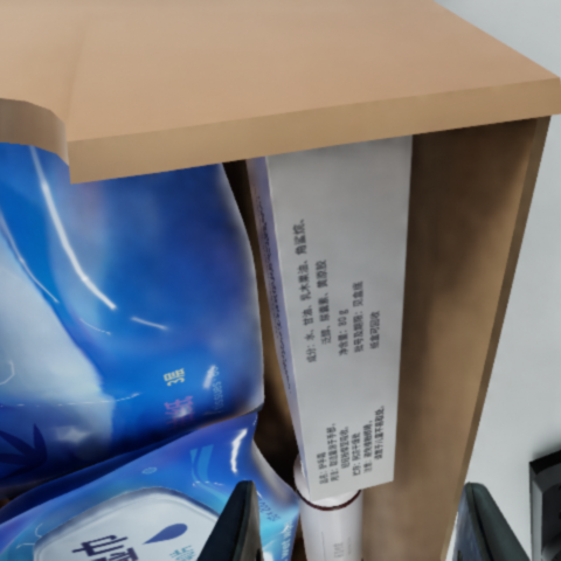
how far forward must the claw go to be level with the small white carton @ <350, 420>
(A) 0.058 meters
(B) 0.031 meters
B
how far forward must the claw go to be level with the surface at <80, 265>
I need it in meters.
0.022 meters.
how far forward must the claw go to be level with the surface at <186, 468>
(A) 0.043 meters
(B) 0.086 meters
A
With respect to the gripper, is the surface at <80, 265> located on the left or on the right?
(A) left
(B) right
A
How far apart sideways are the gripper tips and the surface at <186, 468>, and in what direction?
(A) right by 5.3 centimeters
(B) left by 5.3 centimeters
B
